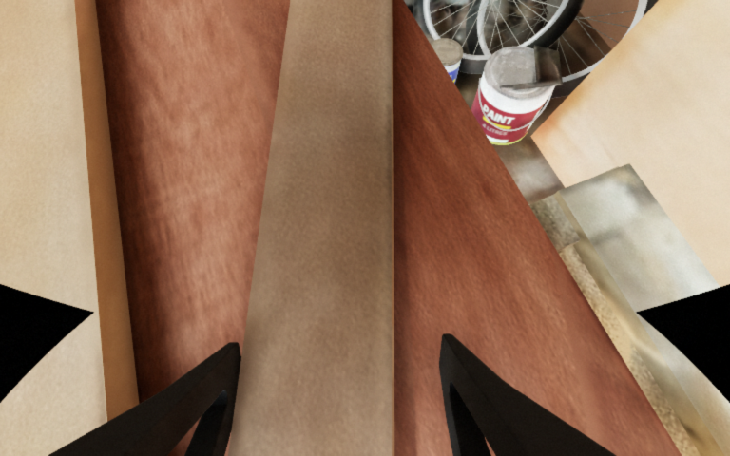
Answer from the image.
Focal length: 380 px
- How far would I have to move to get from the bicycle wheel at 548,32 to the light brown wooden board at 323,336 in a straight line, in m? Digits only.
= 1.143
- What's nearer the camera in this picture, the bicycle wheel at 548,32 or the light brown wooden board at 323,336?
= light brown wooden board
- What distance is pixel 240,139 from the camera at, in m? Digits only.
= 0.178
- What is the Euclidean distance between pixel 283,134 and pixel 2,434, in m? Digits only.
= 0.136
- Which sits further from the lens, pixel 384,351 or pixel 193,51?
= pixel 193,51
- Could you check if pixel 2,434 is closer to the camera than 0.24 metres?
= Yes.
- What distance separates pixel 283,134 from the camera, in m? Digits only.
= 0.157
